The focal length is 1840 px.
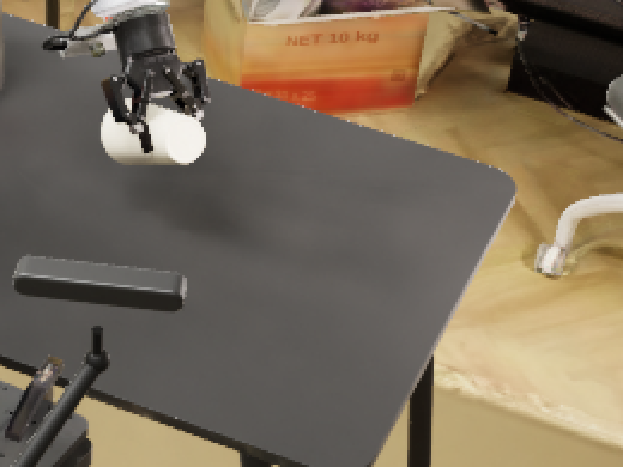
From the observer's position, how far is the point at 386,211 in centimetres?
257.5

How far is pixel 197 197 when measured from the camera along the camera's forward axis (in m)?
2.554

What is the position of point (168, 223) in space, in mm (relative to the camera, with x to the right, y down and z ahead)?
(-193, -13, 2501)

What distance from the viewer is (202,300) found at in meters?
2.384

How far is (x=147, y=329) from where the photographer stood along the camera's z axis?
232.9 cm

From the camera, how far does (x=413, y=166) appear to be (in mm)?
2666

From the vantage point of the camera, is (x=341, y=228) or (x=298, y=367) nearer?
(x=298, y=367)

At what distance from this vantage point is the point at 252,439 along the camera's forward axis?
2195 millimetres

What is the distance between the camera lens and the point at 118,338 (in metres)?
2.309

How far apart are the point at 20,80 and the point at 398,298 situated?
0.694 metres

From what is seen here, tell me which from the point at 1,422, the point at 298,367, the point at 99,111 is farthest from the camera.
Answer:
the point at 99,111

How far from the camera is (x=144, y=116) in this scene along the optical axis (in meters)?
2.348

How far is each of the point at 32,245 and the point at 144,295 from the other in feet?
1.998

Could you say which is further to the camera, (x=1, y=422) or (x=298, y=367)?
(x=298, y=367)

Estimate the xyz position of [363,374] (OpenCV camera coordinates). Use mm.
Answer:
(65, 177, 2306)

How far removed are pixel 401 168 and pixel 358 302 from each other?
313 millimetres

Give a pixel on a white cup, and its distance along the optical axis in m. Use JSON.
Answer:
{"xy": [173, 140], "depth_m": 2.335}

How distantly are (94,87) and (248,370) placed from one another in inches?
25.05
